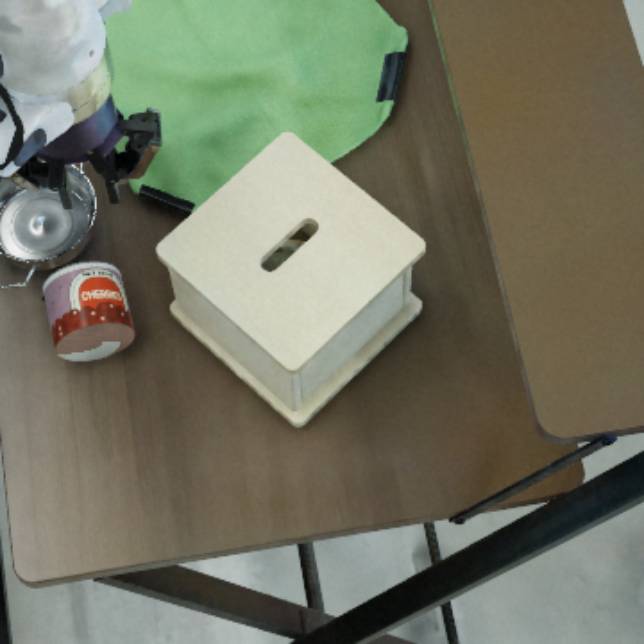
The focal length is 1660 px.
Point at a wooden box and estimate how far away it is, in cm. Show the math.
Location: (301, 195)
Edges: (214, 195), (375, 355)
Size in the image = √((375 − 214)² + (355 − 195)²) = 227 px
Actual size ≈ 18.5 cm
Distance = focal length × actual size ÷ size in the image = 1660 × 18.5 ÷ 227 = 135.3 cm
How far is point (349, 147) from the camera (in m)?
1.42
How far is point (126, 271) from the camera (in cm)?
138.7
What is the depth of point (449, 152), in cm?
141.3
